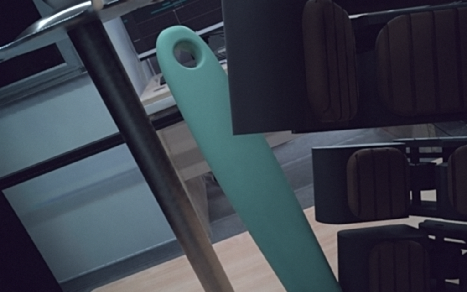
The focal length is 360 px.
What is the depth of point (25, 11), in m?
1.318
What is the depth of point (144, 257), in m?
1.738
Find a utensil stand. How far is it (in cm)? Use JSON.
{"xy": [87, 39], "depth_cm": 17.7}
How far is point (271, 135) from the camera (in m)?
1.589
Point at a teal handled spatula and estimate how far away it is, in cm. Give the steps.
Pixel: (208, 86)
Endpoints: (217, 181), (272, 150)
Size in the image = sqrt((272 - 217)^2 + (181 - 150)^2) = 63 px
Actual size: about 1.7 cm
Distance from the camera = focal length * actual size / size in the image = 360 * 1.7 / 63 = 9.7 cm
